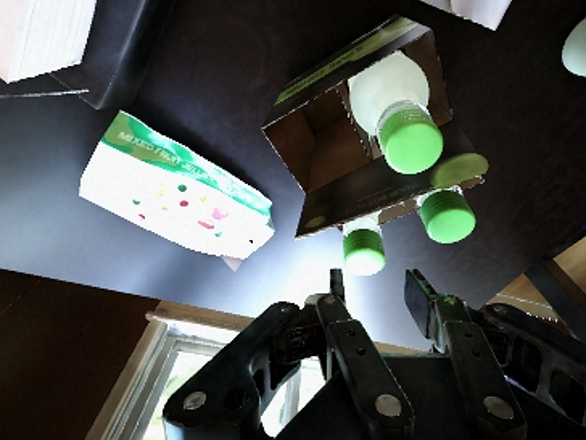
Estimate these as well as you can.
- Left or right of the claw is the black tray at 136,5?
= left
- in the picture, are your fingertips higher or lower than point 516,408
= higher
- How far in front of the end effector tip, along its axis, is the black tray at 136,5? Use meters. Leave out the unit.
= 0.067
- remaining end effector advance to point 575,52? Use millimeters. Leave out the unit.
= 88
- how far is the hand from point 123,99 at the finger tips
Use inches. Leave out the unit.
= 10.8
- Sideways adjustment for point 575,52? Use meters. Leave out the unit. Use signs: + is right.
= 0.173
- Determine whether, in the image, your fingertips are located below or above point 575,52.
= below
